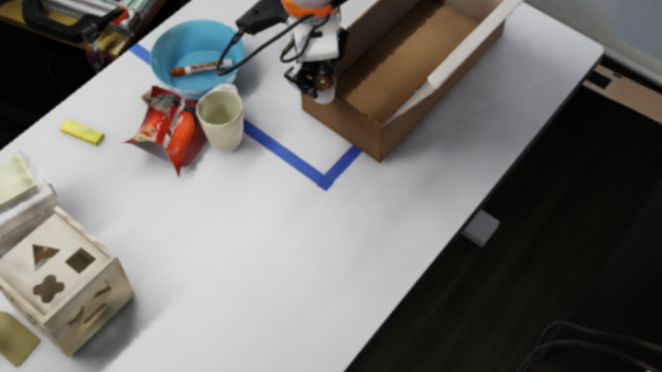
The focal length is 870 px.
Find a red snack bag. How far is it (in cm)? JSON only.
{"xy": [181, 135], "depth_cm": 155.8}
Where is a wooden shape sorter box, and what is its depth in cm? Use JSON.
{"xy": [77, 321], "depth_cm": 133.8}
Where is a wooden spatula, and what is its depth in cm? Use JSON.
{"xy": [6, 334], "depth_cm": 138.9}
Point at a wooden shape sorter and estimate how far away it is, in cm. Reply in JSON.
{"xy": [23, 281], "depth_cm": 131.0}
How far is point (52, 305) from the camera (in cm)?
129.1
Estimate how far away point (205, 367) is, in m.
1.380
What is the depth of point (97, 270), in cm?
131.5
